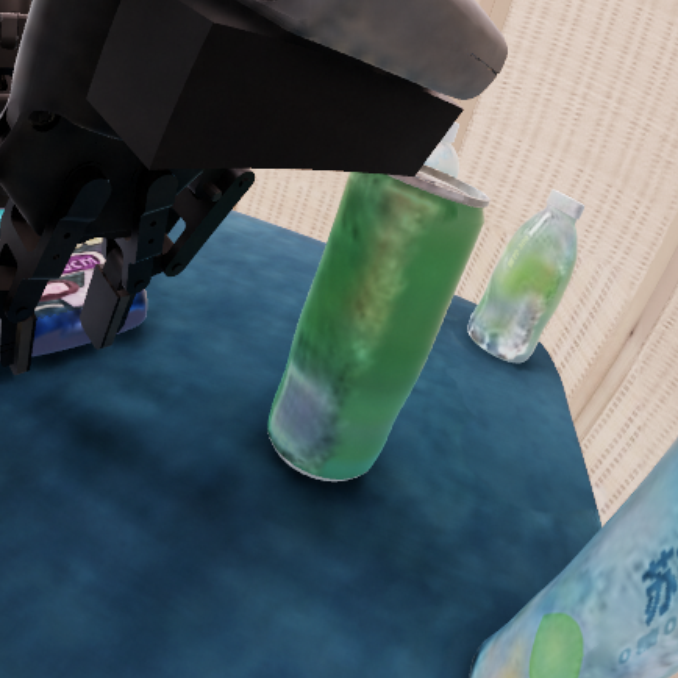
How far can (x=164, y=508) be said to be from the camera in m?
0.189

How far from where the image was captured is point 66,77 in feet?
0.332

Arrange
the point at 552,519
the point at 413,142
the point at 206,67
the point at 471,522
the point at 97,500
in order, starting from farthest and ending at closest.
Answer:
the point at 552,519, the point at 471,522, the point at 97,500, the point at 413,142, the point at 206,67

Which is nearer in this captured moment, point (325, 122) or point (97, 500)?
point (325, 122)

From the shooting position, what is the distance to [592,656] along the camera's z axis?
116mm

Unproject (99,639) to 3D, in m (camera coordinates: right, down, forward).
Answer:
(-0.076, 0.098, 0.132)

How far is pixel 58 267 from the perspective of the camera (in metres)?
0.152

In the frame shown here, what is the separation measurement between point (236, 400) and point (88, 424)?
3.17 inches

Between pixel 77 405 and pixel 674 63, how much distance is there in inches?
44.20

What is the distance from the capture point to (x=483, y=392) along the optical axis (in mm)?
366

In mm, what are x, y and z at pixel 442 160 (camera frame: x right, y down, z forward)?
(79, -133, 361)

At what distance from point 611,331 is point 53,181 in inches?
43.01

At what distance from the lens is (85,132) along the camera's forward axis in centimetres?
12.6

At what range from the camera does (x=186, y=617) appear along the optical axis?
0.152m

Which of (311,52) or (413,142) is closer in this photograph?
(311,52)

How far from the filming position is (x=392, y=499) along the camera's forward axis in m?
0.240

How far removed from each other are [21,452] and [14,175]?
0.403 feet
